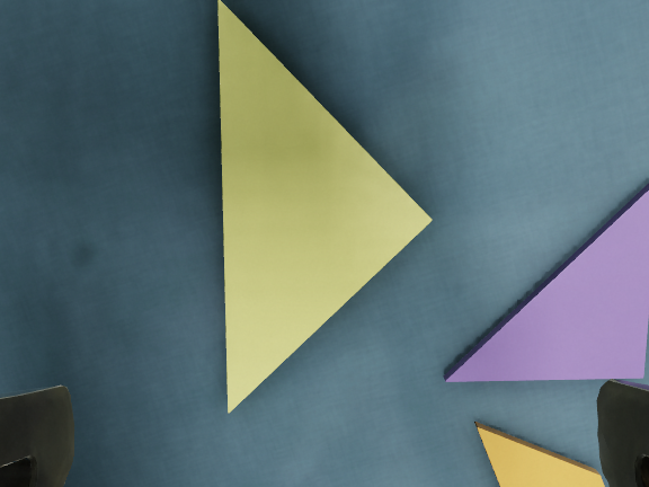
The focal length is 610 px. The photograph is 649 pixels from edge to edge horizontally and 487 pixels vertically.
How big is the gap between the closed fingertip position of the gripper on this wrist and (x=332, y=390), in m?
0.083

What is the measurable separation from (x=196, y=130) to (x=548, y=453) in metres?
0.145

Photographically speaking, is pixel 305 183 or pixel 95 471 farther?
pixel 95 471

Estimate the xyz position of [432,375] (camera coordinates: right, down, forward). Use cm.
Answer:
(3.3, 4.1, 18.8)

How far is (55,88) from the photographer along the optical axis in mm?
174

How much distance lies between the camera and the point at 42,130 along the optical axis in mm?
176

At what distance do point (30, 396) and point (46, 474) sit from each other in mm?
15

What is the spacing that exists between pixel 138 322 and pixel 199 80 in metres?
0.075

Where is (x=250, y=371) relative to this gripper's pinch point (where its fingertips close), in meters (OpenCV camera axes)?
(-0.024, 0.008, 0.076)

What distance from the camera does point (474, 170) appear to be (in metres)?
0.177

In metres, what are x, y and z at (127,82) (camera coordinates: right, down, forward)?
(-0.056, -0.046, 0.173)

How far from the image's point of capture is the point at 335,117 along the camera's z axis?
0.572ft

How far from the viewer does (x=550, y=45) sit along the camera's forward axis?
0.559ft

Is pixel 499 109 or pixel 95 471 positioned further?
pixel 95 471

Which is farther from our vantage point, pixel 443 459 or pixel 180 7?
pixel 443 459

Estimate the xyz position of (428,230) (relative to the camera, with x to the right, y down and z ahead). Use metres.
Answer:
(0.031, -0.004, 0.180)

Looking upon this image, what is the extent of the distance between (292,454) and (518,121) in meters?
0.123

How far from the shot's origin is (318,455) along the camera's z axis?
193mm

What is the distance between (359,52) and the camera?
17.1 cm

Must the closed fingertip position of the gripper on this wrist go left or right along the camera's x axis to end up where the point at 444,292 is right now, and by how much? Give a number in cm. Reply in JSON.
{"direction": "right", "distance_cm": 3.4}

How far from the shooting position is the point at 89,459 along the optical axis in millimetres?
194

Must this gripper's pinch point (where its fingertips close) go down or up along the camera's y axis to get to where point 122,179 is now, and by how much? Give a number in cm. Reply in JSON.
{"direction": "up", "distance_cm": 4.9}

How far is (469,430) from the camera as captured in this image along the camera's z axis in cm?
19.1

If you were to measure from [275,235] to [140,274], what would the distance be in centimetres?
4.3
